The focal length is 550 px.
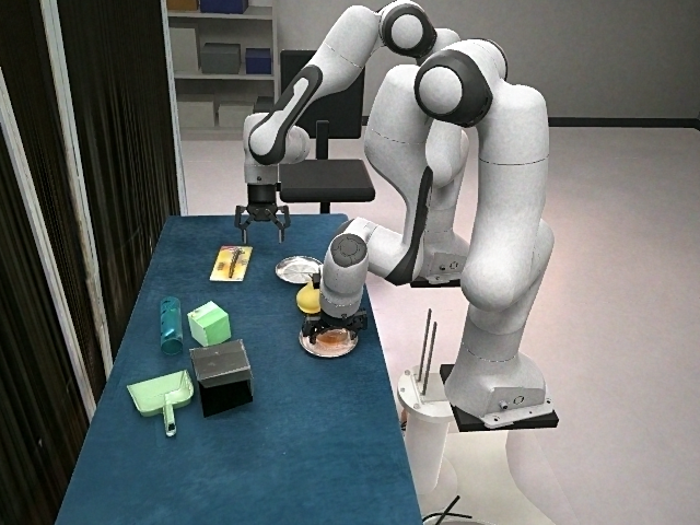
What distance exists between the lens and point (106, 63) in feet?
4.753

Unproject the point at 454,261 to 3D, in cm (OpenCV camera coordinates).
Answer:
(28.8, -0.2, 151.4)

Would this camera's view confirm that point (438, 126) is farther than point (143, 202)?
No

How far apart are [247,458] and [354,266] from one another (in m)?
0.408

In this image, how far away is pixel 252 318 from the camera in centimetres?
136.3

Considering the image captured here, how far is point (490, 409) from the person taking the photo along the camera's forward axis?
109.2 centimetres

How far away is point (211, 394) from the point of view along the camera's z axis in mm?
1141

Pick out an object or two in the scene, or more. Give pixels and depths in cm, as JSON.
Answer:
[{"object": "light green cube block", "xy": [216, 325], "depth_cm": 124.5}, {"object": "teal cylinder", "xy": [168, 328], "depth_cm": 124.3}, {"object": "yellow carded package", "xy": [229, 268], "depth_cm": 151.9}, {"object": "black box", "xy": [218, 369], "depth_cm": 106.4}, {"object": "light green dustpan", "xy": [176, 386], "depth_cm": 115.5}]

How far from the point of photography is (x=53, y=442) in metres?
1.110

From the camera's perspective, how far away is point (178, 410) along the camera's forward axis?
3.620 feet

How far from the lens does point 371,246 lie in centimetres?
108.3

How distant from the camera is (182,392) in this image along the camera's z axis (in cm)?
114.3

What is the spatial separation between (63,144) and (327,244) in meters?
0.761

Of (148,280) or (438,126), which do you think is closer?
(438,126)

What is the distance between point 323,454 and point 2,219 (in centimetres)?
69.4

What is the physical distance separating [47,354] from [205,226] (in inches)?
28.86

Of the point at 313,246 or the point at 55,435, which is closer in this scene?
the point at 55,435

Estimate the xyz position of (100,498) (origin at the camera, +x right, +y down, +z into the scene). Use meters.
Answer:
(-0.425, 0.401, 0.934)
